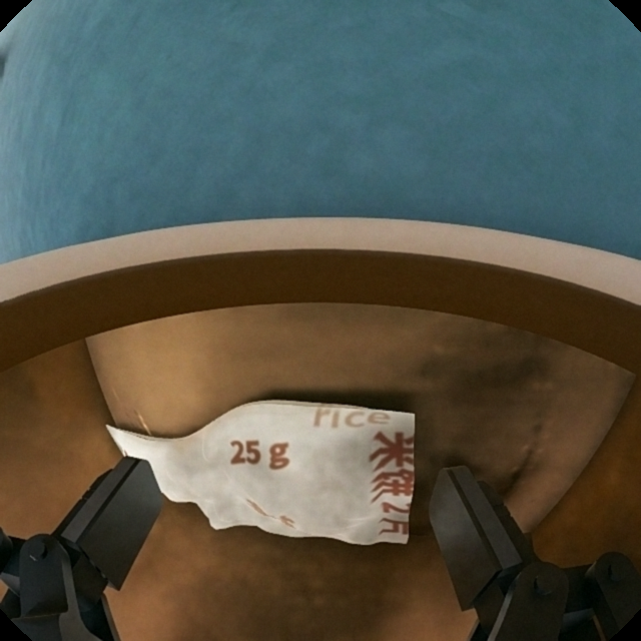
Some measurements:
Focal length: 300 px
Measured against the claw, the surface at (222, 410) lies left.
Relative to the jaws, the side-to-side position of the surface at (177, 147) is three centimetres left.
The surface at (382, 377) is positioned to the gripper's right.
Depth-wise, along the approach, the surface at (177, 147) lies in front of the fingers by two centimetres.
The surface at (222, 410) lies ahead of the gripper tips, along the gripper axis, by two centimetres.
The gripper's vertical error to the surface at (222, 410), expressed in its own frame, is one centimetre up.
